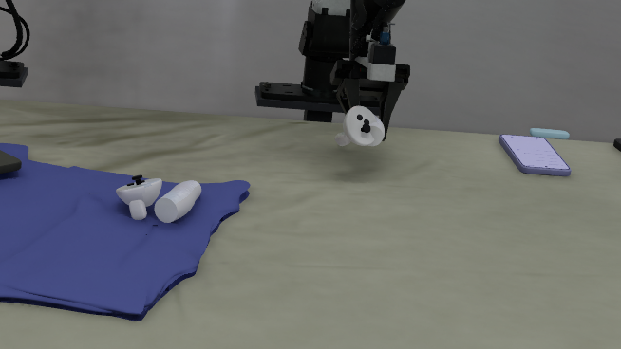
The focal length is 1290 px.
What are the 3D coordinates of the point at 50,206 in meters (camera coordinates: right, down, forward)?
(-0.307, 0.038, 1.534)

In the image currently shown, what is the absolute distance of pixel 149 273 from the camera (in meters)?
1.352

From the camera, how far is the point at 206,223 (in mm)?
1511

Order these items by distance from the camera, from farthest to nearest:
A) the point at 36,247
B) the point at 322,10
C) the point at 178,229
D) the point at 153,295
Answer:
the point at 322,10 > the point at 178,229 > the point at 36,247 > the point at 153,295

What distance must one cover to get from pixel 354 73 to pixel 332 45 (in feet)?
1.052

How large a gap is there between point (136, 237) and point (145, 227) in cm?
3.5

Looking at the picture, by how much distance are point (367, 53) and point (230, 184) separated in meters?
0.274

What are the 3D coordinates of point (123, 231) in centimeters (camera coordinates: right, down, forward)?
(-20.9, 6.4, 145.4)

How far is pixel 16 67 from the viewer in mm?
2055

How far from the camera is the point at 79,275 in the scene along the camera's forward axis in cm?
132.8

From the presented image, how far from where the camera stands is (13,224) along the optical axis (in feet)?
4.825

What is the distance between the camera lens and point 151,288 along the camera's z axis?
4.324ft

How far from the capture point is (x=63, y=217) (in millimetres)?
1500

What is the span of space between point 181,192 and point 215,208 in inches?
2.61

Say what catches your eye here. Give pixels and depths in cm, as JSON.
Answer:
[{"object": "white vr controller", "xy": [367, 128], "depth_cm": 168.7}]

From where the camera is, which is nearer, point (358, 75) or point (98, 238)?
point (98, 238)

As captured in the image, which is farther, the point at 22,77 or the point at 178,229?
the point at 22,77

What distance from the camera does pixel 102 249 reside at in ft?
4.588
